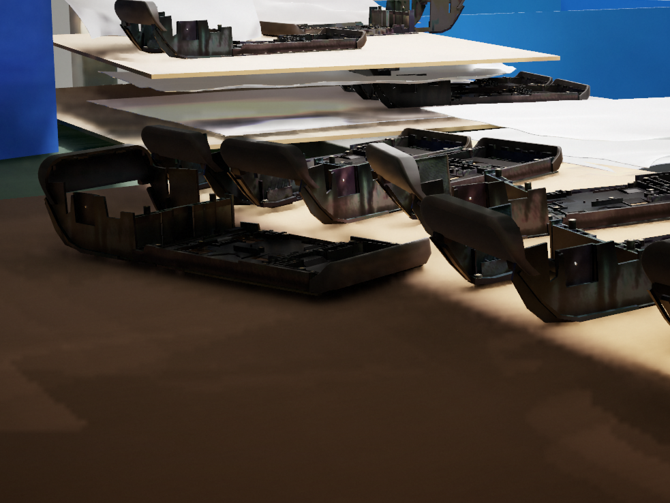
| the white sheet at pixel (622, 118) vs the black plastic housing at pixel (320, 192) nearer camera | the black plastic housing |
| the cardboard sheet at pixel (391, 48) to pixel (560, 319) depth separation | 71.7 centimetres |
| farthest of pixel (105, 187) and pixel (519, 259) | pixel (105, 187) |
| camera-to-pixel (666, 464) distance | 46.4 centimetres |
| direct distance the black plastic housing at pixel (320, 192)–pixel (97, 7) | 55.5 centimetres |
